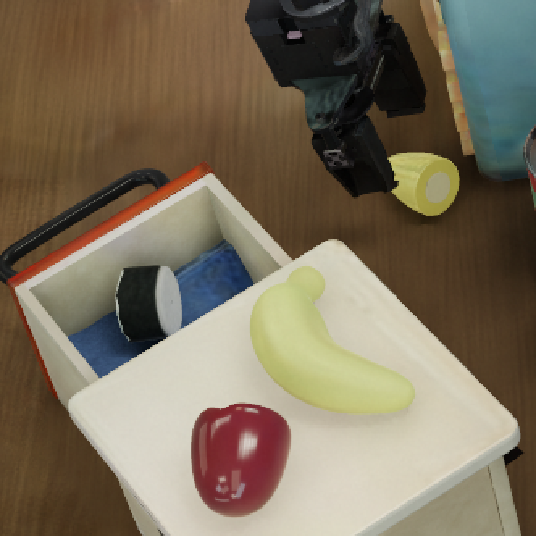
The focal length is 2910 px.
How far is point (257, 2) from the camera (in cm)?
140.8
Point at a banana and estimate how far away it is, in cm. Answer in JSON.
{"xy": [326, 365], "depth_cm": 126.0}
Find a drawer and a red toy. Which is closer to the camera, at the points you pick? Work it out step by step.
Drawer: at (84, 286), depth ≈ 139.9 cm
Red toy: at (238, 485), depth ≈ 122.4 cm
Compare the depths: 122.4 < 139.9
Closer to the camera: red toy
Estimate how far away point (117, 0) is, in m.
1.634
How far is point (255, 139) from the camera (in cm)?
154.3
